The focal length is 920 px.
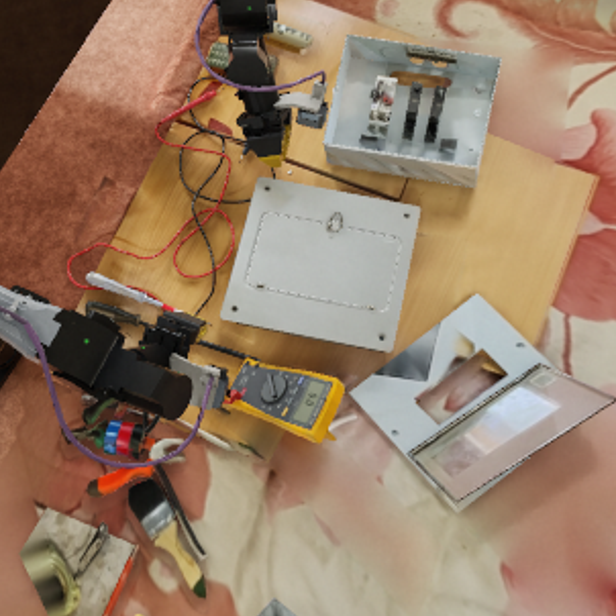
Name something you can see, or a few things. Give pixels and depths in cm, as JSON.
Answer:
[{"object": "grey open metal box", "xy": [429, 147], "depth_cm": 153.7}, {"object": "paint brush", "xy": [143, 502], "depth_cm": 135.8}, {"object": "grey box cover", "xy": [306, 286], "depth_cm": 140.7}, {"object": "yellow multimeter", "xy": [311, 413], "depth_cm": 128.3}]

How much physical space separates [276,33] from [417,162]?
357 millimetres

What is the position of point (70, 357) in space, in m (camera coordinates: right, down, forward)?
(-0.265, 0.055, 1.063)

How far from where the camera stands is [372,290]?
1.401m

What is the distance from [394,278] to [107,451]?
49.4 centimetres

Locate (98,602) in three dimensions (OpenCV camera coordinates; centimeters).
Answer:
(-28.9, 41.0, 132.8)

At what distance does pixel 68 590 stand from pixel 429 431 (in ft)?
1.831

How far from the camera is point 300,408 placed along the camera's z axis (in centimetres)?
129.7

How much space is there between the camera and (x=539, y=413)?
1.323m

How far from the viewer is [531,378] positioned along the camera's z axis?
1.375 m

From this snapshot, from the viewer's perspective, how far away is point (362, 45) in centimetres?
155.2

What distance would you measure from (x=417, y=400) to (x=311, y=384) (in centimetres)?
18.4

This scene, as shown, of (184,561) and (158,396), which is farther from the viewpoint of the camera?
(184,561)

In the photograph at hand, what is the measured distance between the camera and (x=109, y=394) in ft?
3.709

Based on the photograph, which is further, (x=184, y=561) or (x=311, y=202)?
(x=311, y=202)

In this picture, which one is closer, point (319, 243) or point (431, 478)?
point (431, 478)

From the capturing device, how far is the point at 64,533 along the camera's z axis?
4.458 ft

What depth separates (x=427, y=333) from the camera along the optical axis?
4.690 feet
